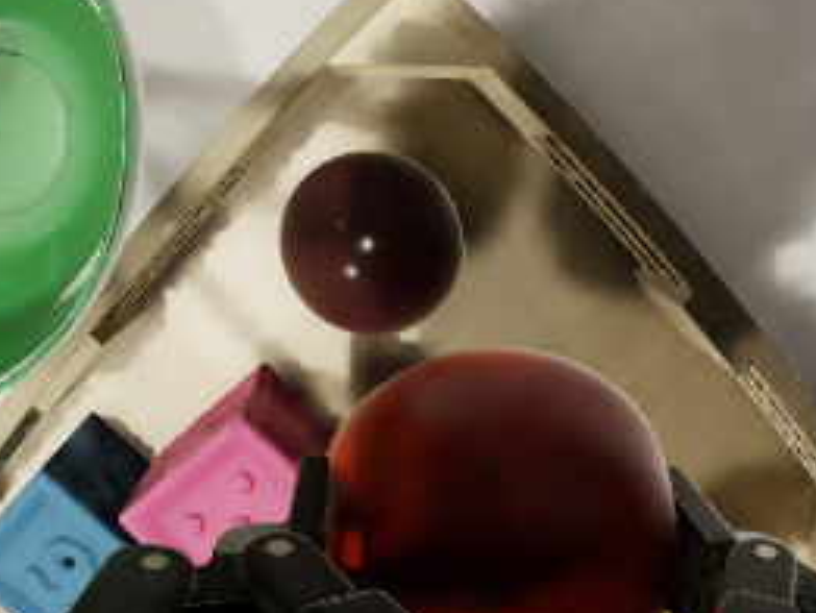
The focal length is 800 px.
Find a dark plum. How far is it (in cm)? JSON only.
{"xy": [386, 270], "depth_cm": 20.8}
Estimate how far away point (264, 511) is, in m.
0.236
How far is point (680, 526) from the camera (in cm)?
14.3
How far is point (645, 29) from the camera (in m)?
0.232
